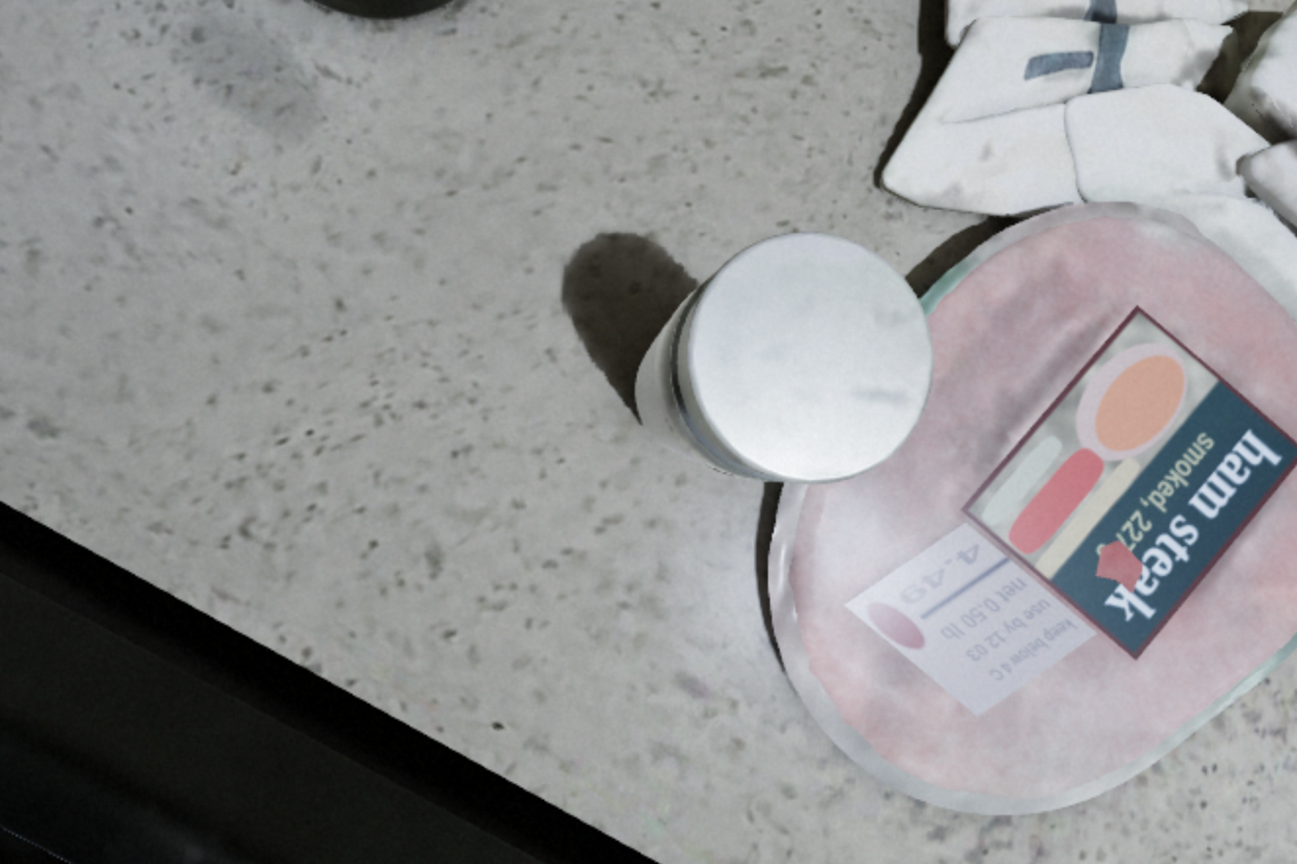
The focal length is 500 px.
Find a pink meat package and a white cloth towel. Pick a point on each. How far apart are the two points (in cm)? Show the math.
Pink meat package: pixel (1151, 528), depth ≈ 16.8 cm
White cloth towel: pixel (998, 134), depth ≈ 18.3 cm
Difference in the image plane ≈ 14.7 cm
Depth difference = 18.3 - 16.8 = 1.5 cm
Straight-line distance = √(difference in the image plane² + depth difference²) = √(14.7² + 1.5²) = 14.8 cm
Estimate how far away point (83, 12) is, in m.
0.17
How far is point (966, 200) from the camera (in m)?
0.19
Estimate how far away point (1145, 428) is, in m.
0.17
